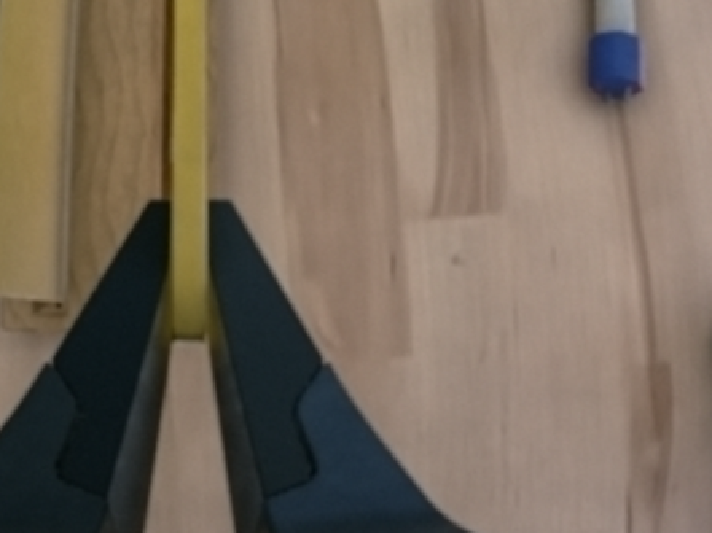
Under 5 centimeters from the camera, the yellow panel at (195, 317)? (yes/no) No.
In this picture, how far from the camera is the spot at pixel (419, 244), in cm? Around 28.6 centimeters.
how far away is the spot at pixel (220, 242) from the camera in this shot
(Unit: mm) The spot at pixel (220, 242) sits about 98 millimeters away.
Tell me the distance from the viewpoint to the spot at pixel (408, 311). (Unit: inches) Roughly 11.2 inches from the viewpoint.
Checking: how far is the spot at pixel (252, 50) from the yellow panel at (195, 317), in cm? It comes to 20.6 centimeters.
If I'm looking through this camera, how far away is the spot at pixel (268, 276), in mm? About 94 millimeters from the camera.
